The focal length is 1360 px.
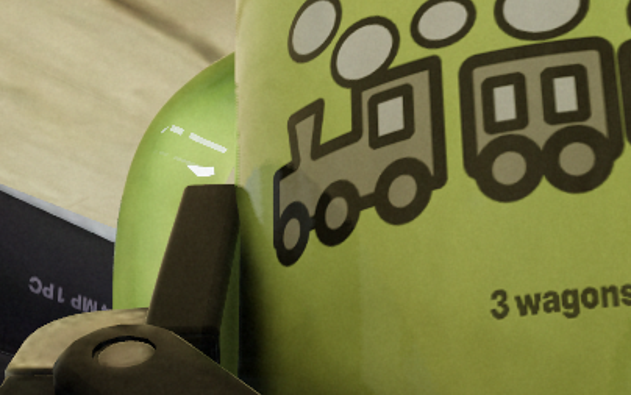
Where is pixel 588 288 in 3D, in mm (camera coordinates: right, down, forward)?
(23, 8, 112)

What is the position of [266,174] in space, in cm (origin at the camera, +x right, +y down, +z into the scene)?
(-0.5, -0.2, 14.1)

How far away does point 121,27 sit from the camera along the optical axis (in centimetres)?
22.8

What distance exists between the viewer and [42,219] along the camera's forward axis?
0.673 meters

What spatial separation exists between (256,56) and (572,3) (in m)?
0.040

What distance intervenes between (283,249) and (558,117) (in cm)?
3.1

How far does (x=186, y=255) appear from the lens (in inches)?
5.51

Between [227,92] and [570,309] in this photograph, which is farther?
[227,92]

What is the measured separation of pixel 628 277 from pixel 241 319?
0.046 metres

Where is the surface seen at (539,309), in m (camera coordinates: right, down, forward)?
(0.019, 0.009, 0.113)

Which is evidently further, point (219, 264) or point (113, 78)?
point (113, 78)

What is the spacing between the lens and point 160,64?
0.241 metres

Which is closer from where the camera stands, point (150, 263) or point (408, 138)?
point (408, 138)

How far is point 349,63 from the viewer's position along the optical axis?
132mm

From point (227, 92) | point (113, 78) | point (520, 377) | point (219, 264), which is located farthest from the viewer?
point (113, 78)

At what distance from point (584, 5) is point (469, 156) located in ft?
0.057

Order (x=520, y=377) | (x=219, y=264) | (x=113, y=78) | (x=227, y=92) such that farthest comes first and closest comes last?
(x=113, y=78) > (x=227, y=92) > (x=219, y=264) > (x=520, y=377)

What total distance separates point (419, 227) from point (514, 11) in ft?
0.071

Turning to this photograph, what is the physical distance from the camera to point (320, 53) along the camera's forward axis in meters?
0.136

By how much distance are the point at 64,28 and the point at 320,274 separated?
11.5 centimetres

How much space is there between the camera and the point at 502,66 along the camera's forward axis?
0.122m

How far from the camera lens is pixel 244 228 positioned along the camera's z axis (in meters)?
0.146

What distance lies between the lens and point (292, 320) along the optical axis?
0.130 metres
